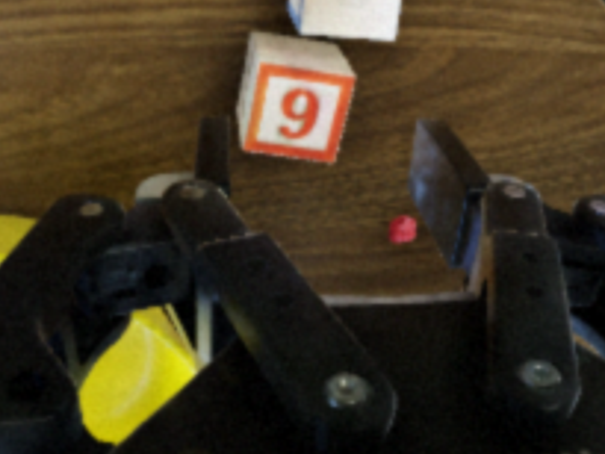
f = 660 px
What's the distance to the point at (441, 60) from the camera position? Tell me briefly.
Close to 0.222 m.

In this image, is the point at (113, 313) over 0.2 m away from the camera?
No.

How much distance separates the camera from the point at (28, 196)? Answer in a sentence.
The point at (28, 196) sits about 0.231 m away.

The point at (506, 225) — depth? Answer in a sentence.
Its depth is about 0.118 m.

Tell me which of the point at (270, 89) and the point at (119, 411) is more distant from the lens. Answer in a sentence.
The more distant is the point at (119, 411).

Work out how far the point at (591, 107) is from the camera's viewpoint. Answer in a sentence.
The depth is 0.240 m.

